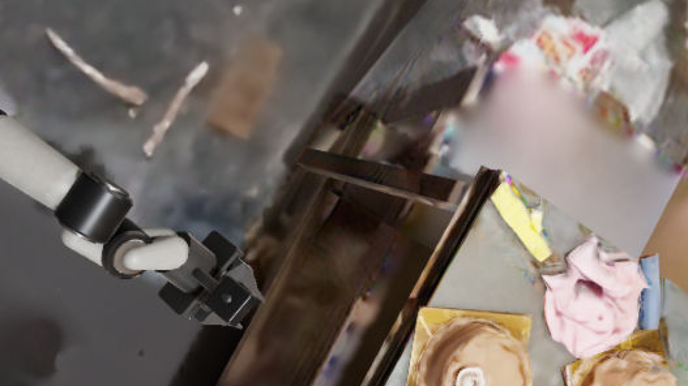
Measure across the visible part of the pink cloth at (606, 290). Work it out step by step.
Real span: about 15.7 cm
Endpoints: (548, 332), (638, 267)
Span in pixels = sqrt((638 - 548)^2 + (332 - 267)^2) = 111 px
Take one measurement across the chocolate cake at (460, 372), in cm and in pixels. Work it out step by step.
Real span: about 16.1 cm
Endpoints: (408, 369), (532, 377)
Span in pixels = sqrt((532 - 408)^2 + (377 - 369)^2) = 124 px
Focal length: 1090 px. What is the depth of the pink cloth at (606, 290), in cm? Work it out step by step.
Depth = focal length * real span / span in pixels = 1090 * 15.7 / 111 = 154.2 cm
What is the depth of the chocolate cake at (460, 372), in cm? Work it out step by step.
Depth = focal length * real span / span in pixels = 1090 * 16.1 / 124 = 141.5 cm
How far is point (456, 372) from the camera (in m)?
1.359
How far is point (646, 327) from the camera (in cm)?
154.0
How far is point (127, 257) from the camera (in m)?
1.178
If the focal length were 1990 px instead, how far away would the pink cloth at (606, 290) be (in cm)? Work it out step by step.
Depth = focal length * real span / span in pixels = 1990 * 15.7 / 111 = 281.5 cm
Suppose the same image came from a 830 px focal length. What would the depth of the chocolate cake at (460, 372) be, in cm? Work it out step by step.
Depth = focal length * real span / span in pixels = 830 * 16.1 / 124 = 107.8 cm
